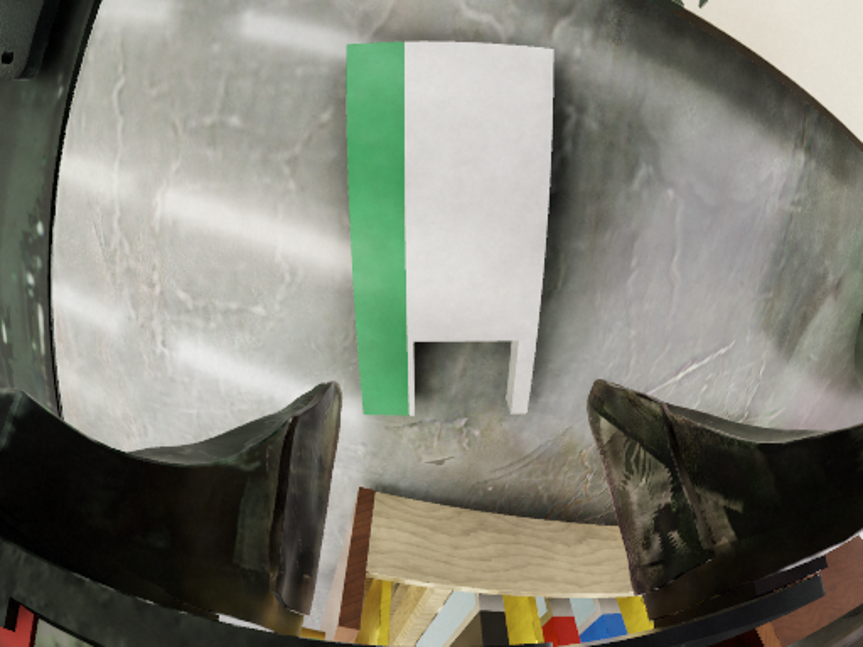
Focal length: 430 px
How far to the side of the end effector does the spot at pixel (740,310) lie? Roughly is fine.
Right 14 cm.
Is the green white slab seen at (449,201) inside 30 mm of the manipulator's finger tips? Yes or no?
No.
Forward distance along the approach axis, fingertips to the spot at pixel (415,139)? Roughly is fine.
Roughly 5 cm.
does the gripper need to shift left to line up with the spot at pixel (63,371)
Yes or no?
Yes.
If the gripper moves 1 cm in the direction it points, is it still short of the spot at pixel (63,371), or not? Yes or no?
Yes.
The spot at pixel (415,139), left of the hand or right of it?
Left.
